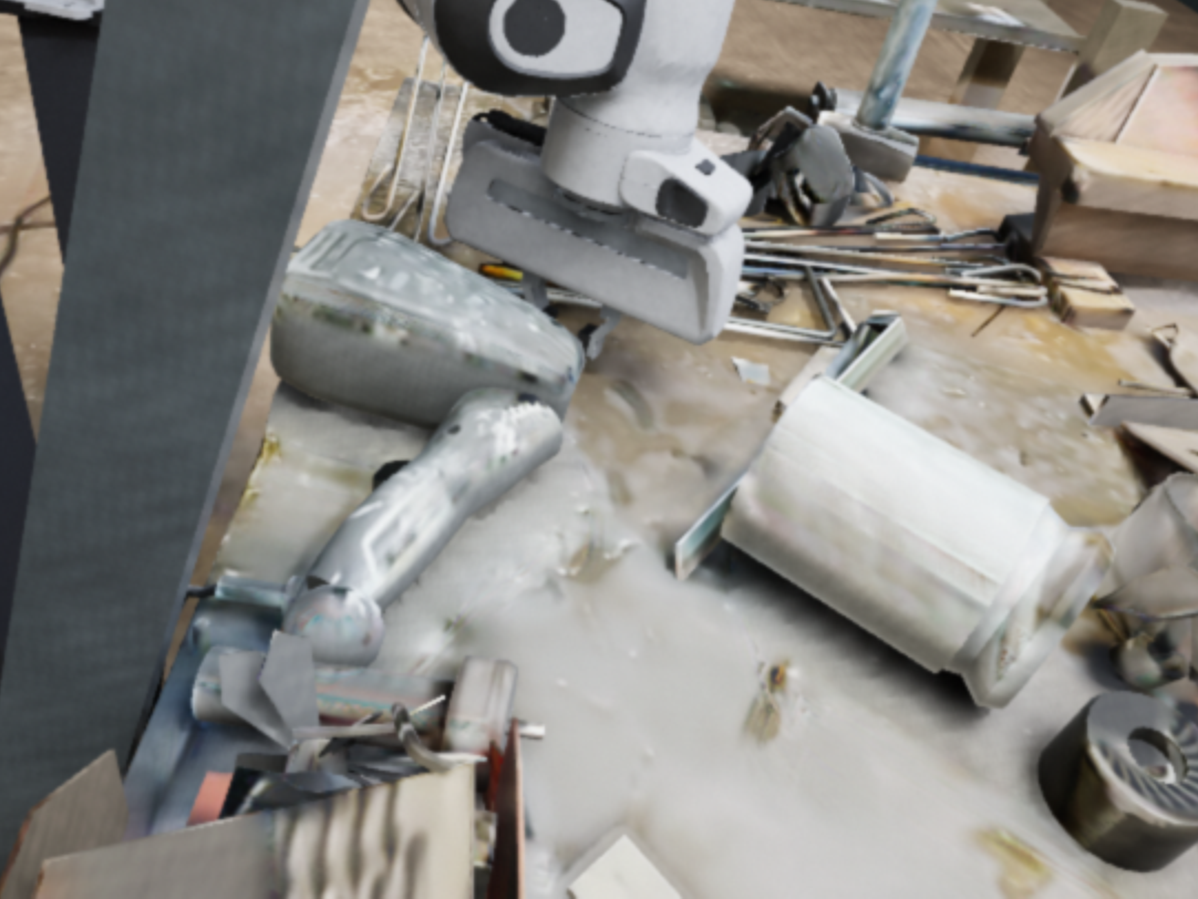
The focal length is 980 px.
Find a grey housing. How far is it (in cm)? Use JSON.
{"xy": [452, 364], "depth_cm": 56.2}
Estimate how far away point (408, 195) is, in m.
0.810
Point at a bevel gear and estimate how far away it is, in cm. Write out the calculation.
Location: (1117, 749)
Edge pixels: (1076, 842), (1194, 724)
Span in pixels = sqrt((1194 - 1076)^2 + (842 - 724)^2) = 167 px
True span: about 8.2 cm
Depth = focal length * true span / span in pixels = 980 * 8.2 / 167 = 48.1 cm
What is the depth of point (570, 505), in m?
0.584
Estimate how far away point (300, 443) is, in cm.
58.5
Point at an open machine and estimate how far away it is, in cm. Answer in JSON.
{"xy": [315, 793], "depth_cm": 32.2}
